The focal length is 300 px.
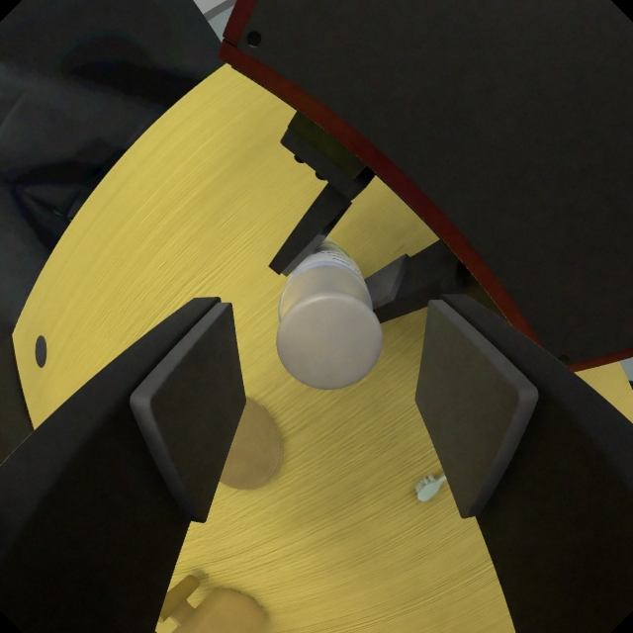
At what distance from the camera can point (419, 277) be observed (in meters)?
0.10

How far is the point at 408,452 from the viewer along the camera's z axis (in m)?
0.22

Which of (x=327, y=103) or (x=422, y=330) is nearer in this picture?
(x=327, y=103)

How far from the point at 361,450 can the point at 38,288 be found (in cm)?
62.7

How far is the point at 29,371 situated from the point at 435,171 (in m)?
0.69

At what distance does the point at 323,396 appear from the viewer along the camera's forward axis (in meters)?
0.25

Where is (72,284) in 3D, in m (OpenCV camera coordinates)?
(-0.386, -0.051, 0.360)

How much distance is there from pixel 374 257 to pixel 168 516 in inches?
9.58

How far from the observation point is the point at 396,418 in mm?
231

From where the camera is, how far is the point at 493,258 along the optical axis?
0.219 ft

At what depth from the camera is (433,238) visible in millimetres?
240

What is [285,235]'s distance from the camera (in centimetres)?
27.4

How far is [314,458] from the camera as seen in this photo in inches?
9.55

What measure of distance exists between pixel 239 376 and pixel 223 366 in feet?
0.04

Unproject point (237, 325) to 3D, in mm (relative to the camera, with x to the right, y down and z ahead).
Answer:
(-74, 9, 275)

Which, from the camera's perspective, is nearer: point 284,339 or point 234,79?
point 284,339

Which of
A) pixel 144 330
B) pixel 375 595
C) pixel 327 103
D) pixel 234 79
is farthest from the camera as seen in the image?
pixel 234 79

